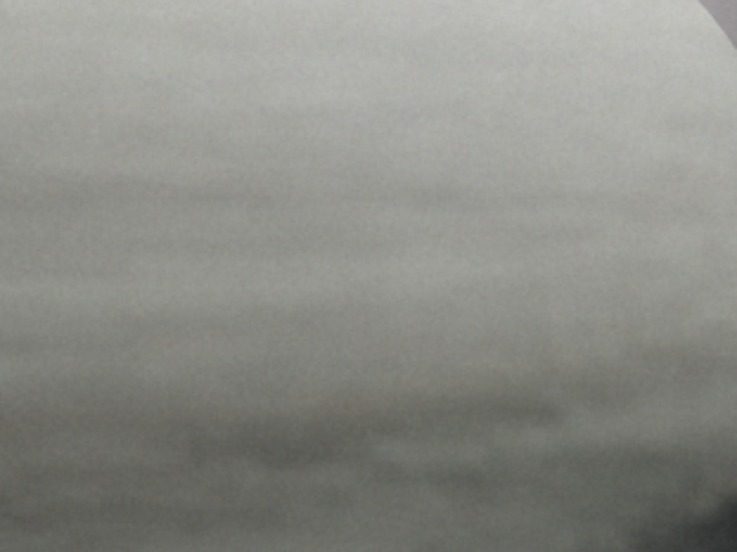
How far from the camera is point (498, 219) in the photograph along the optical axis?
2.70 inches

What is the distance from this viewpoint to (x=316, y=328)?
65 millimetres

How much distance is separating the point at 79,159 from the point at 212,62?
12mm

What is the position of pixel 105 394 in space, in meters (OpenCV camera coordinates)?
(-0.015, 0.007, 0.063)

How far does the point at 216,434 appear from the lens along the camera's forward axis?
6.4 centimetres

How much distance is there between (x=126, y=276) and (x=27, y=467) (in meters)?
0.012

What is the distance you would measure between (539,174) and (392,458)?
2.0 centimetres

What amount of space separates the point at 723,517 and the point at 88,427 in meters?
0.042

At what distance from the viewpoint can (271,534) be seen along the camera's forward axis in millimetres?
65

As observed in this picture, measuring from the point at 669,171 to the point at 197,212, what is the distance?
0.031 meters

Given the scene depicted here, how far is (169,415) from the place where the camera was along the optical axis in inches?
2.49

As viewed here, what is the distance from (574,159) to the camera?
71 mm

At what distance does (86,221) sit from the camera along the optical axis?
0.065 m

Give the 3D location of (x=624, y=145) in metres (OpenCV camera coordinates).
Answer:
(0.017, -0.009, 0.072)

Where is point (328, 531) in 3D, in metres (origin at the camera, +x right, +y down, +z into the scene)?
(-0.002, 0.015, 0.065)

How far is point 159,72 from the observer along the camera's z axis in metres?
0.071

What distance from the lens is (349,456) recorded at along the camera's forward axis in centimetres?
6.5
